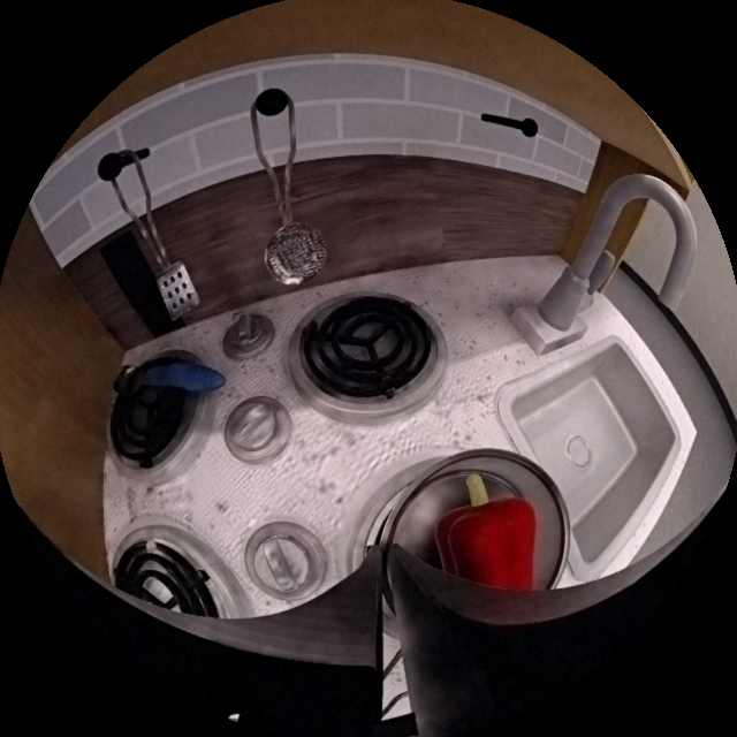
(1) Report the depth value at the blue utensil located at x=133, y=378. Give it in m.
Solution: Around 0.174 meters.
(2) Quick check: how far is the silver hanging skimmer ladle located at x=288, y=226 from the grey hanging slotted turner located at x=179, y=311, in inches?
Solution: Around 4.5 inches.
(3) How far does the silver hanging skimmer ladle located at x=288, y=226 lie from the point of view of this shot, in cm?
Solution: Around 15.5 centimeters.
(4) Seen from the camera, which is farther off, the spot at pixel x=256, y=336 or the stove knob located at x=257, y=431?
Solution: The spot at pixel x=256, y=336.
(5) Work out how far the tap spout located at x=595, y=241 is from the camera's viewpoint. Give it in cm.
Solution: Around 13.9 centimeters.
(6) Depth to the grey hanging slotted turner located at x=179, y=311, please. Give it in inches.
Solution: Around 6.7 inches.
